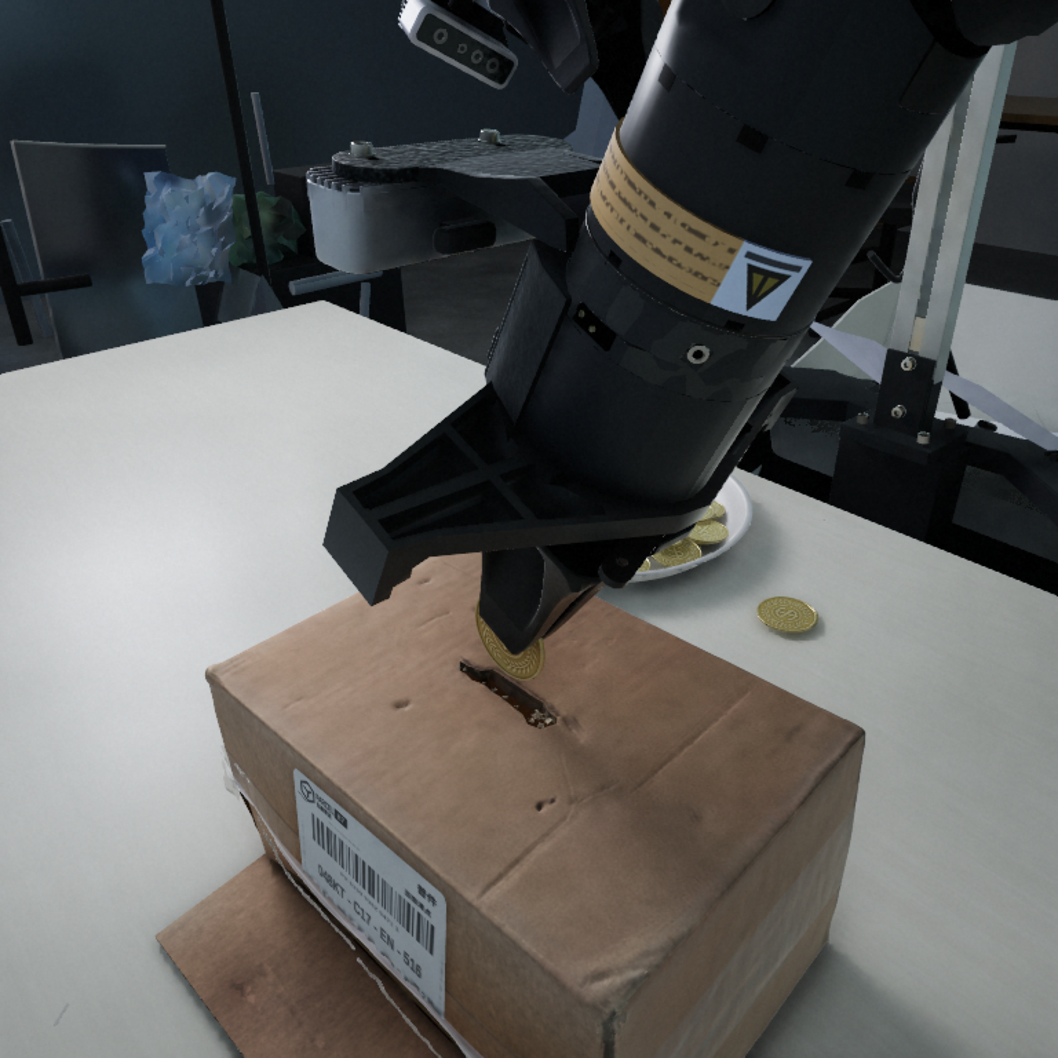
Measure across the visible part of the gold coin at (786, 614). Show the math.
True span: about 3.5 cm
Edge pixels: (757, 614), (816, 614)
Apparent span = 816 - 757 = 59 px
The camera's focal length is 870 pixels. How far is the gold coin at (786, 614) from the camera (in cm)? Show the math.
Distance = focal length * true span / apparent span = 870 * 3.5 / 59 = 51.6 cm
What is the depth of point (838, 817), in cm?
29.4
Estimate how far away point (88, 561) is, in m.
0.590
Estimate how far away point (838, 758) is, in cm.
27.8
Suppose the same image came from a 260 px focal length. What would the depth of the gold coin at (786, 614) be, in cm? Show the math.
Distance = focal length * true span / apparent span = 260 * 3.5 / 59 = 15.4 cm
